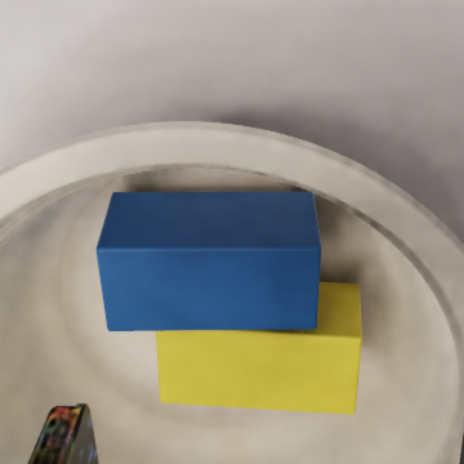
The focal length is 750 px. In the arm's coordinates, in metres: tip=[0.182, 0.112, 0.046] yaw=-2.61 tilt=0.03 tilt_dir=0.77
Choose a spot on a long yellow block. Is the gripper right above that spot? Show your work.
Long yellow block: at (322, 382)
Going straight down, the gripper lands at: (282, 290)
Gap right in the picture ≈ 0.012 m
Gap up in the picture ≈ -0.031 m
Picture right, in the arm's axes = (cos(yaw), sin(yaw)) = (cos(-2.61), sin(-2.61)) = (-0.862, -0.507)
Picture up, in the arm's axes = (-sin(yaw), cos(yaw)) = (0.507, -0.862)
Move = gap right * picture right + gap up * picture up = 0.012 * (-0.862, -0.507) + (-0.031) * (0.507, -0.862) = (-0.026, 0.021) m
Target = tip + move = (0.182, 0.112) + (-0.026, 0.021) = (0.156, 0.133) m
Length of the move = sqrt((-0.026)^2 + 0.021^2) = 0.033 m
Lined up (within 0.02 m)? 0.033 >= 0.02, so no
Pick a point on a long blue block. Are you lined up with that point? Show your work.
Long blue block: at (209, 279)
Going straight down, the gripper lands at: (282, 290)
Gap right in the picture ≈ -0.019 m
Gap up in the picture ≈ 0.004 m
Picture right, in the arm's axes = (cos(yaw), sin(yaw)) = (cos(-2.61), sin(-2.61)) = (-0.862, -0.507)
Picture up, in the arm's axes = (-sin(yaw), cos(yaw)) = (0.507, -0.862)
Move = gap right * picture right + gap up * picture up = -0.019 * (-0.862, -0.507) + 0.004 * (0.507, -0.862) = (0.018, 0.006) m
Target = tip + move = (0.182, 0.112) + (0.018, 0.006) = (0.200, 0.118) m
Length of the move = sqrt(0.018^2 + 0.006^2) = 0.019 m
Lined up (within 0.02 m)? 0.019 < 0.02, so yes
